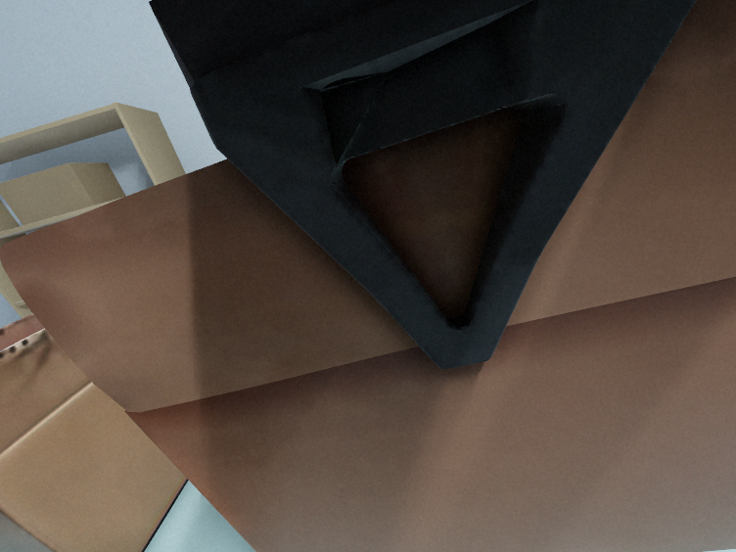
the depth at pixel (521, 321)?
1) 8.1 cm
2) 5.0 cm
1
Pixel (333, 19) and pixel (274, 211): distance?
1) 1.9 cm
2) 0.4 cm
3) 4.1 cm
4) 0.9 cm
3
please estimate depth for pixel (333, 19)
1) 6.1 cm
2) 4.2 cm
2
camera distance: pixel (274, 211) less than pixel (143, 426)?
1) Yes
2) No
1
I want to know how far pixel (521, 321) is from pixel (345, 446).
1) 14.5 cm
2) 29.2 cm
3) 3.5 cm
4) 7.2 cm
4
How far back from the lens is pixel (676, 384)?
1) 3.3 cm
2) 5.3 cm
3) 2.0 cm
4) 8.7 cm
4
